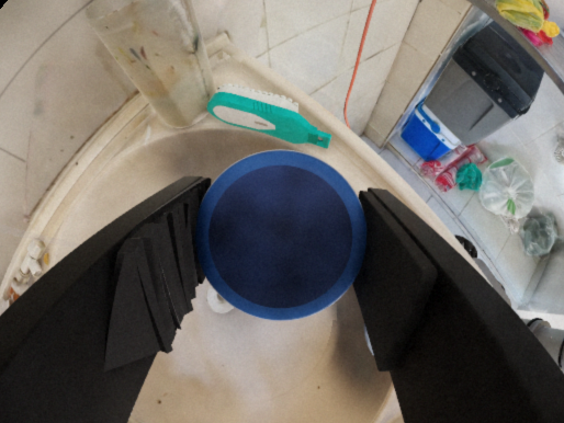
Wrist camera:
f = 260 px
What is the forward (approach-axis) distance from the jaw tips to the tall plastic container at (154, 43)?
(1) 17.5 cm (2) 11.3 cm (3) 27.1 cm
2
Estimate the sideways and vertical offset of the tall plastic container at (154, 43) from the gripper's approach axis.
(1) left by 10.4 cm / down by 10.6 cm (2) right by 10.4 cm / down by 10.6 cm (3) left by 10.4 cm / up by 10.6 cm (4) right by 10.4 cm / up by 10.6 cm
3
